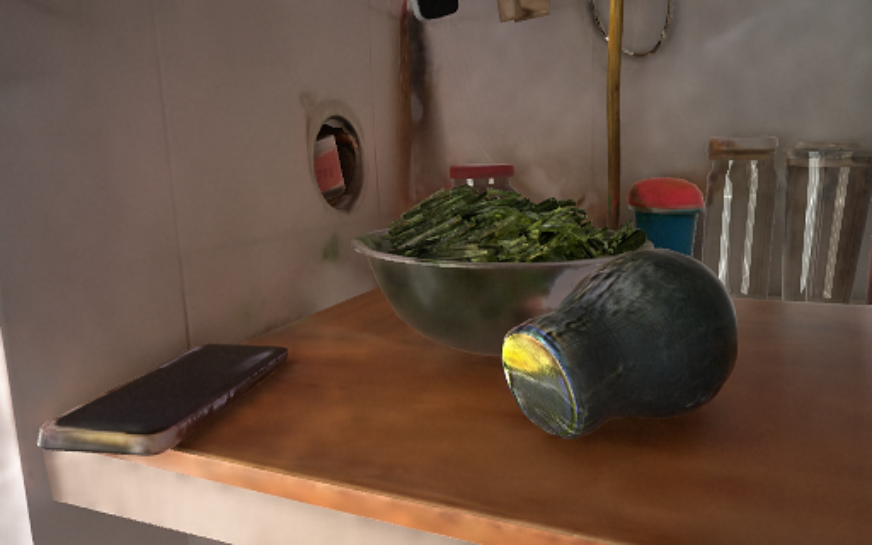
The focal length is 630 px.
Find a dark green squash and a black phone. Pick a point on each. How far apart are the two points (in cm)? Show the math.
Dark green squash: pixel (567, 356), depth ≈ 29.9 cm
Black phone: pixel (206, 368), depth ≈ 42.8 cm
Gap in the image plane ≈ 22.1 cm
Depth gap = 42.8 − 29.9 = 12.9 cm
Straight-line distance = √(gap in the image plane² + depth gap²) = √(22.1² + 12.9²) = 25.6 cm
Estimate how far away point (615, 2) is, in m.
0.634
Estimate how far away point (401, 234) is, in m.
0.487
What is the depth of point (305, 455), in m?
0.321
